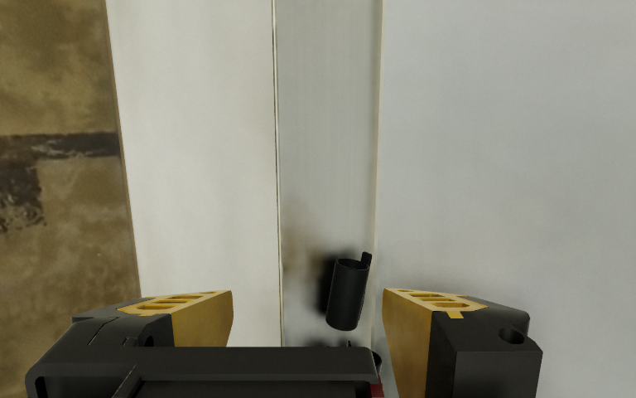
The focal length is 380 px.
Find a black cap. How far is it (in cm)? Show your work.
Pixel: (355, 280)
Opposite edges: (340, 330), (353, 259)
Apparent size = sqrt((353 - 340)**2 + (330 - 259)**2) = 72 px
Actual size ~ 3.4 cm
Distance from the camera = focal length * actual size / apparent size = 380 * 3.4 / 72 = 17.9 cm
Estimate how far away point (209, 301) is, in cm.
13.2
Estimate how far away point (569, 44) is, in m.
0.111
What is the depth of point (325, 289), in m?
0.182
